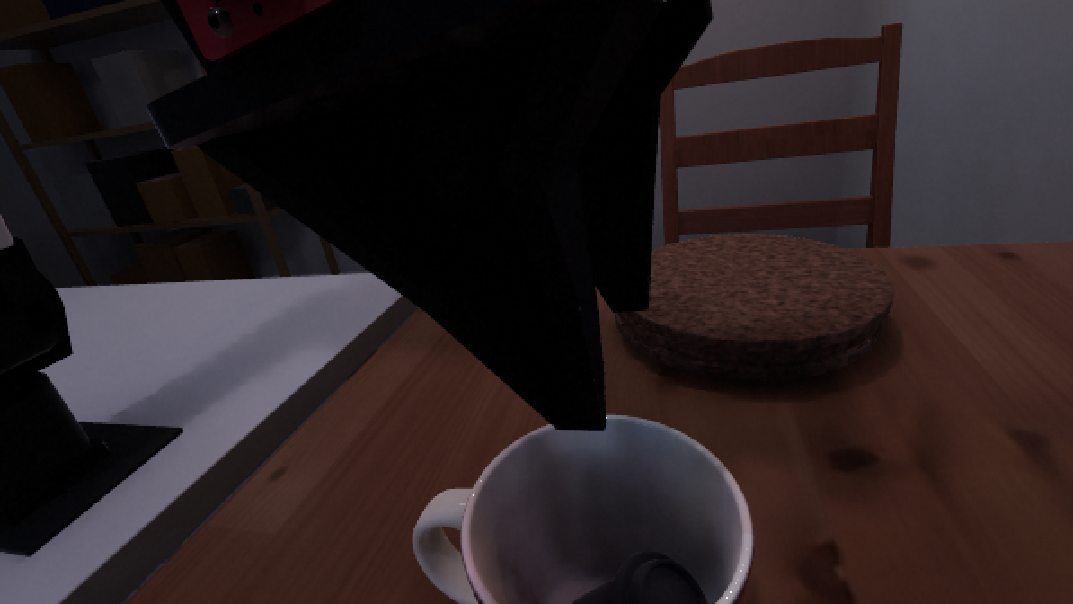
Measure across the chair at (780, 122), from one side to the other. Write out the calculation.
Real size ≈ 34.0 cm
Edges: (779, 229), (781, 43)
Size in the image = sqrt((781 - 779)^2 + (229 - 43)^2) = 186 px
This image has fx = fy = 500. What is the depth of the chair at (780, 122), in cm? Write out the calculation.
Distance = focal length * real size / size in the image = 500 * 34.0 / 186 = 91.4 cm
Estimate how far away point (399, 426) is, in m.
0.319
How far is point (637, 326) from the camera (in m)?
0.353
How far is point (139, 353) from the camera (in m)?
0.444
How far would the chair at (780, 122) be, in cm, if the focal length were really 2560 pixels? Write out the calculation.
Distance = focal length * real size / size in the image = 2560 * 34.0 / 186 = 468.0 cm
